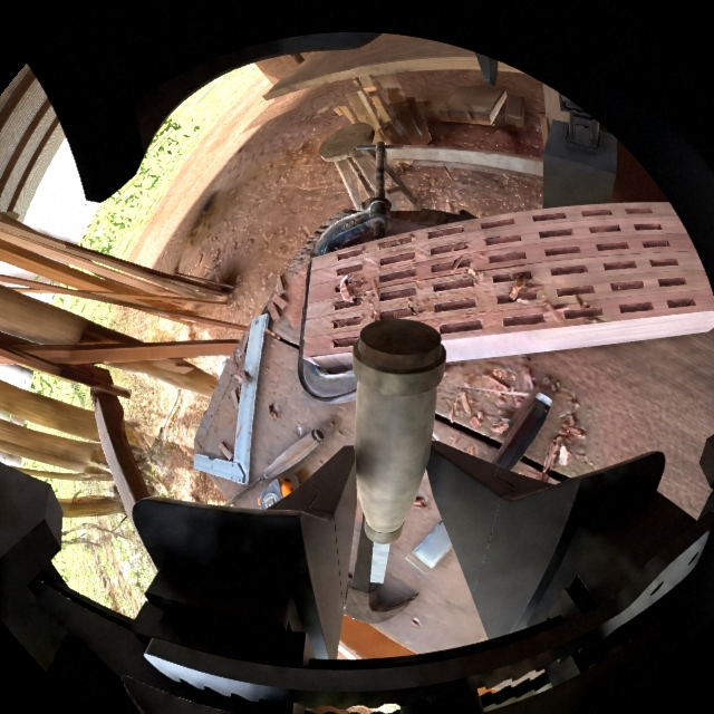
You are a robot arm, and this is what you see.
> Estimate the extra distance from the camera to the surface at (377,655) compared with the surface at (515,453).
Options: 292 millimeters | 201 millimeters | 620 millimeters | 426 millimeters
292 millimeters
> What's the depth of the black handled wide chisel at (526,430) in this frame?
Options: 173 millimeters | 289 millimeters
289 millimeters
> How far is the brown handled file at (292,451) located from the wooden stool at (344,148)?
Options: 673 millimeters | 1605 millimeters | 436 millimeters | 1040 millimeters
1040 millimeters
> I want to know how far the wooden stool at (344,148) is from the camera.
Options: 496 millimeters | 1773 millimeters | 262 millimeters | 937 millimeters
937 millimeters
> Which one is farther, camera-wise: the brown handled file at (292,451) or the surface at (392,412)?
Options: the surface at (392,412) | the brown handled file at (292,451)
the brown handled file at (292,451)
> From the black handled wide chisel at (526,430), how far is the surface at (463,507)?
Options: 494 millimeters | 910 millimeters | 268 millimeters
268 millimeters
